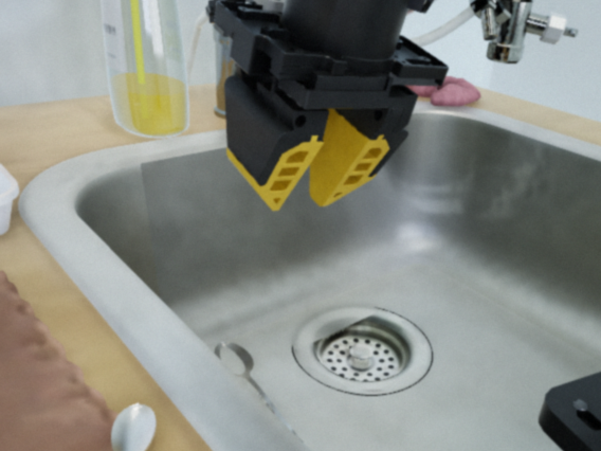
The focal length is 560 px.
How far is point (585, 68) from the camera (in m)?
0.913
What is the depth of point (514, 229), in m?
0.563
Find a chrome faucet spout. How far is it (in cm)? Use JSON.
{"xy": [505, 30], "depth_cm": 36.0}
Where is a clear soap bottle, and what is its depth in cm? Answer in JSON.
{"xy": [137, 36], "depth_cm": 39.7}
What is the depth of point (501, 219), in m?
0.572
